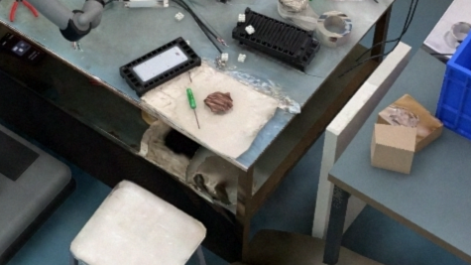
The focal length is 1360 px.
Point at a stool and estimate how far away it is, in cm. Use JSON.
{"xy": [125, 224], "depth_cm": 447.7}
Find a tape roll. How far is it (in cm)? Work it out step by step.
Position in the image: (330, 21)
Edge pixels: (317, 27), (350, 29)
Size in pixels = √((350 − 317)² + (29 − 27)²) = 33 px
True size ≈ 11.6 cm
Depth = focal length × true size ÷ size in pixels = 1360 × 11.6 ÷ 33 = 478.1 cm
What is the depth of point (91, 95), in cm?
500.4
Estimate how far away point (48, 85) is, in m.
5.031
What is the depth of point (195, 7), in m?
4.793
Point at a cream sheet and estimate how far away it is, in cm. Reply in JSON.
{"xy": [249, 114], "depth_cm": 448.4}
